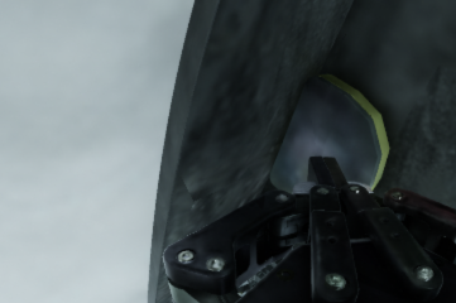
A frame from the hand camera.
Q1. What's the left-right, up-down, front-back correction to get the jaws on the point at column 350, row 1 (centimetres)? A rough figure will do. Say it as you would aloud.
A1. Right two centimetres, up ten centimetres and forward three centimetres.

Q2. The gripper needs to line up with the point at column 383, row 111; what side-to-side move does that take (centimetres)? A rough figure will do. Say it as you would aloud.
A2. Right four centimetres.

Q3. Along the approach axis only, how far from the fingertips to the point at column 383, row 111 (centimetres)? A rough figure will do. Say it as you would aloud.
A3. Two centimetres.

